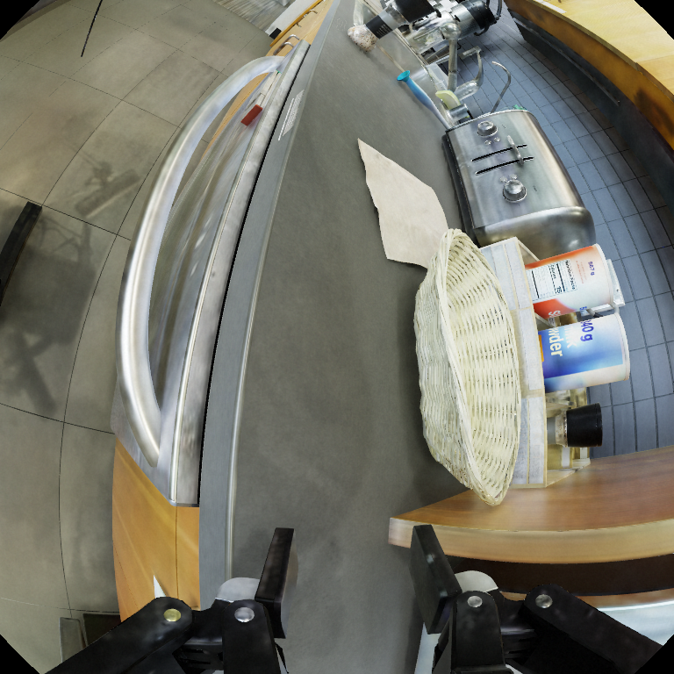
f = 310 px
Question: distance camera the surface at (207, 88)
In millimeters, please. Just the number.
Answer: 1117

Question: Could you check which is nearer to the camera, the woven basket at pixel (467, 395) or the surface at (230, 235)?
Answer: surface at (230, 235)

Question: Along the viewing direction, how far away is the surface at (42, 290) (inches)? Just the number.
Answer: 23.5

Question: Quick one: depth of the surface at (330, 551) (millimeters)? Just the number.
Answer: 145

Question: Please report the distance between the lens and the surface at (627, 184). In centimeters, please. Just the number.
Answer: 43.8

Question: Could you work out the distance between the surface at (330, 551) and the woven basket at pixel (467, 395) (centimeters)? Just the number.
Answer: 20.6

